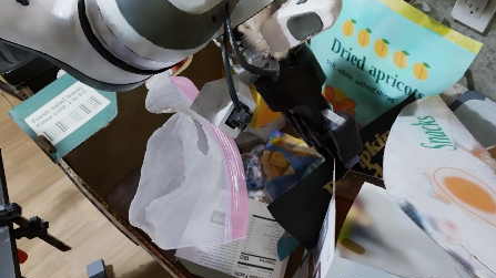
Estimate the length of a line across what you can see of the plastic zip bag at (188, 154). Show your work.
Real size: about 19.7 cm
Endpoints: (188, 80), (188, 246)
Size in the image = 246 - 80 = 166 px
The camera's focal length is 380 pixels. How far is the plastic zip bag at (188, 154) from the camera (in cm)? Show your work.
Distance from the camera = focal length * real size / size in the image = 380 * 19.7 / 166 = 45.1 cm
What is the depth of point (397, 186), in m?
0.314
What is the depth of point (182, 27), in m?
0.277
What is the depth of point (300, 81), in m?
0.382
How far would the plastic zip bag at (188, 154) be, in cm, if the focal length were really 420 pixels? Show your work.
Distance from the camera = focal length * real size / size in the image = 420 * 19.7 / 166 = 49.8 cm
